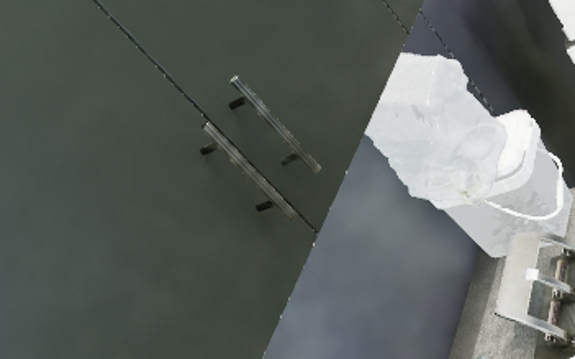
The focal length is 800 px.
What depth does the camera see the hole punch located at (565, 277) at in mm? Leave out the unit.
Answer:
1584
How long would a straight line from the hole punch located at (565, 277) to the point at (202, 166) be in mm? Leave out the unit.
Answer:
971
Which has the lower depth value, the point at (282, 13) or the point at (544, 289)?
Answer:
point at (282, 13)
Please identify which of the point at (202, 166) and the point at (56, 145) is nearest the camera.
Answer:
point at (56, 145)
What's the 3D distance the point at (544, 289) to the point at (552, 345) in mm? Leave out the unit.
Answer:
188
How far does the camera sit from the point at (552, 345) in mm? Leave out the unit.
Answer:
1459
